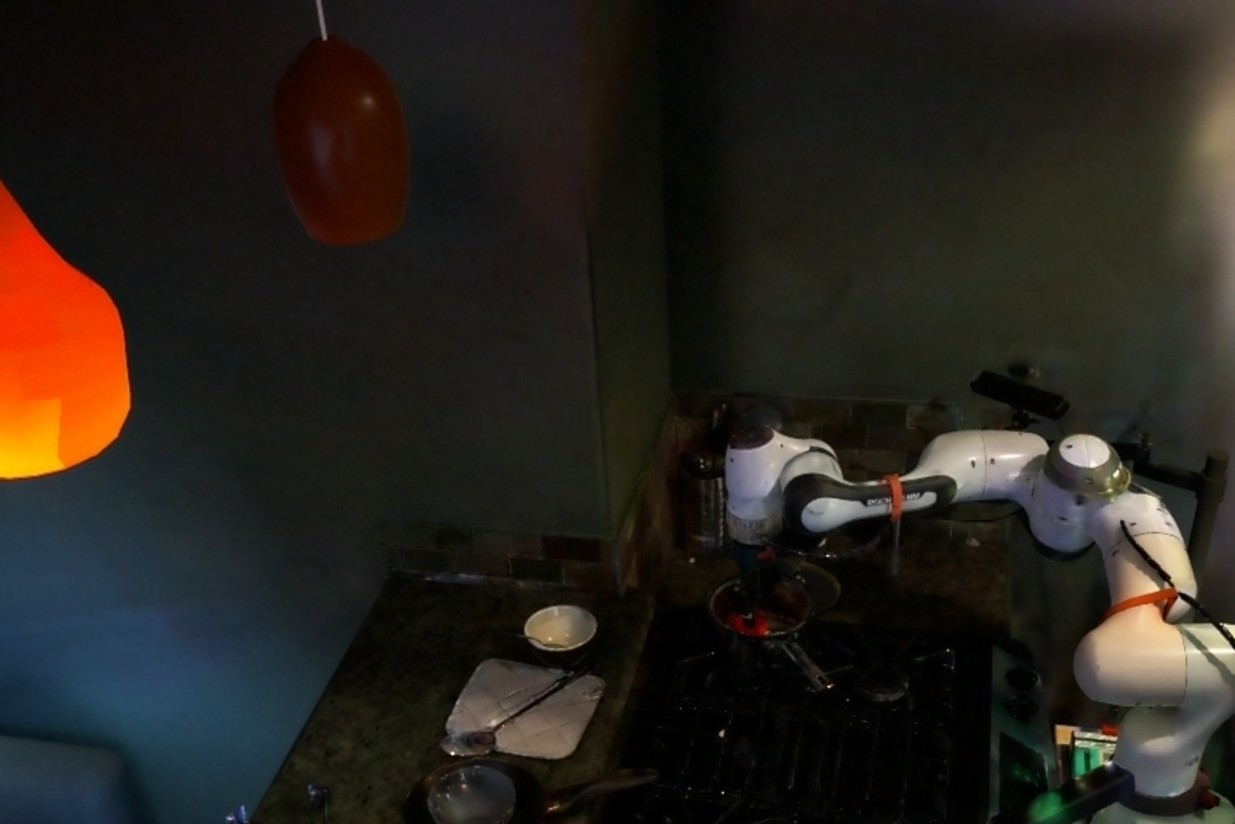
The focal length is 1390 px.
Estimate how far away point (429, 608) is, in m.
2.37
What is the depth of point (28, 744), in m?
2.93
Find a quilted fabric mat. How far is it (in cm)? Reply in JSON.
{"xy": [499, 682], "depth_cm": 217.6}
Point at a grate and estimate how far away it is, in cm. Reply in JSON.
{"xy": [855, 637], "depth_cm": 242.3}
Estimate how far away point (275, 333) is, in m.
2.24
